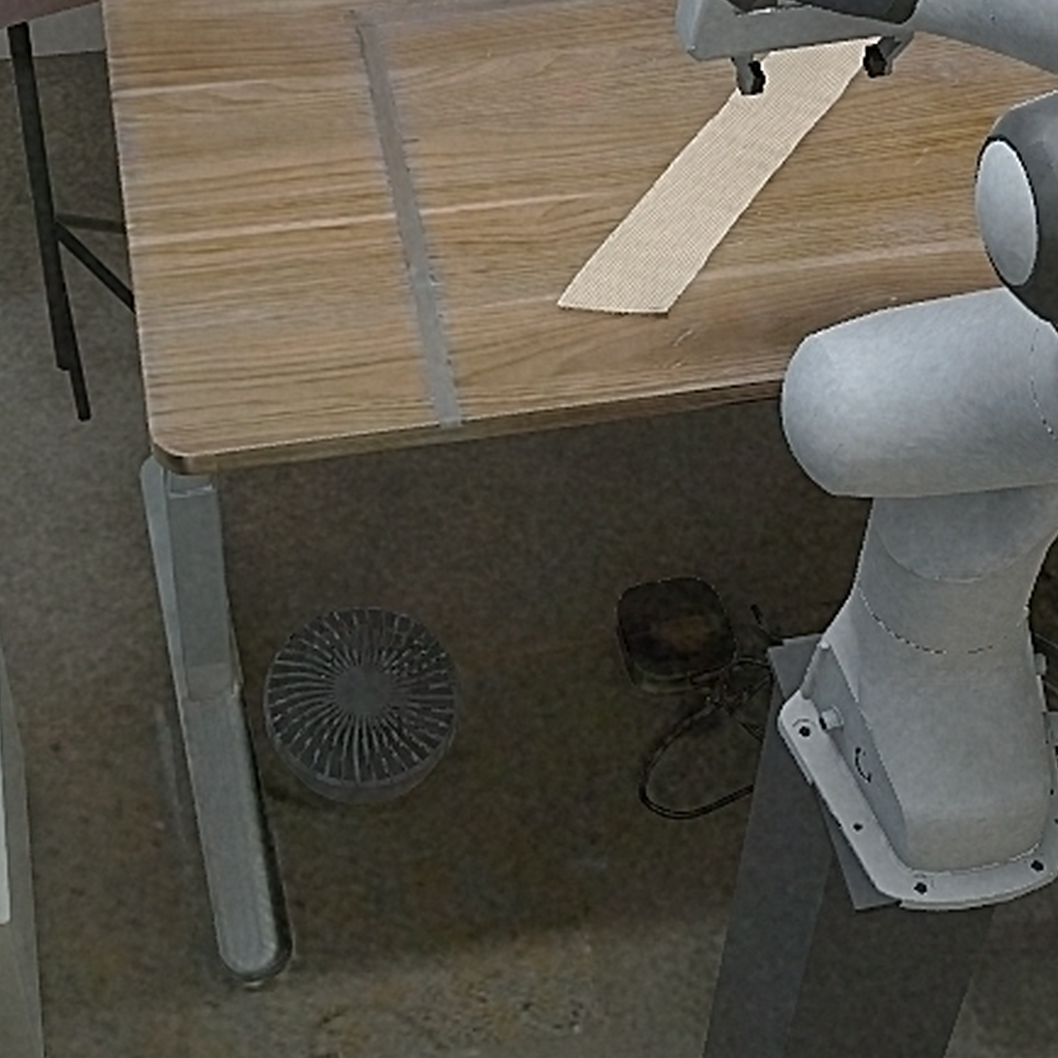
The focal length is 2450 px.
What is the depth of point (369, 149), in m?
2.023
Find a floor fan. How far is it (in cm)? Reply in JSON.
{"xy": [362, 737], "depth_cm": 257.0}
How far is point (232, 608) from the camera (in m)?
2.739
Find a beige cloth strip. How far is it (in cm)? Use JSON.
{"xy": [761, 142], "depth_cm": 206.1}
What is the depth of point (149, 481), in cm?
281.3
